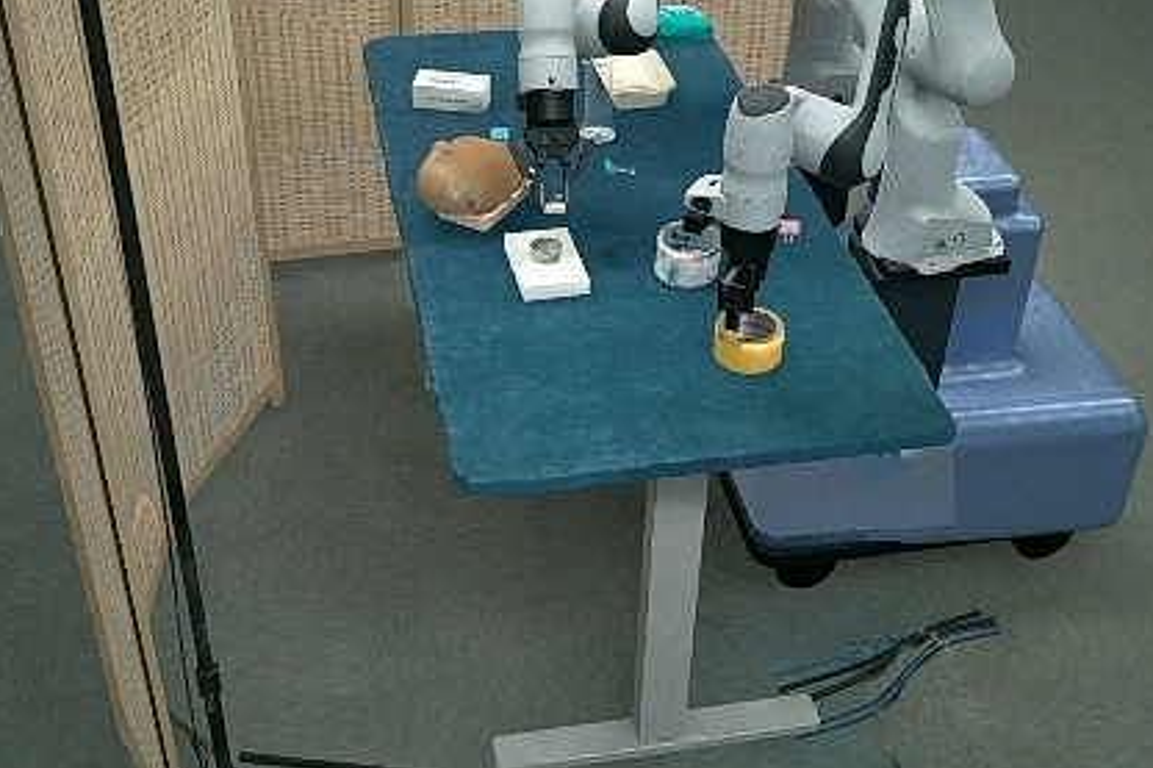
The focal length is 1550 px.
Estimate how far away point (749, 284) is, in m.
2.107
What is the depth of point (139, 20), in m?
2.497
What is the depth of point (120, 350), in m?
2.566
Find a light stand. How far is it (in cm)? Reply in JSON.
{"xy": [142, 311], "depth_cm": 165.3}
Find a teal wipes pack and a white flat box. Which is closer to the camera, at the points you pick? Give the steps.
Teal wipes pack: at (672, 26), depth ≈ 306.4 cm
White flat box: at (577, 281), depth ≈ 234.4 cm
Depths: 234.4 < 306.4
Answer: white flat box
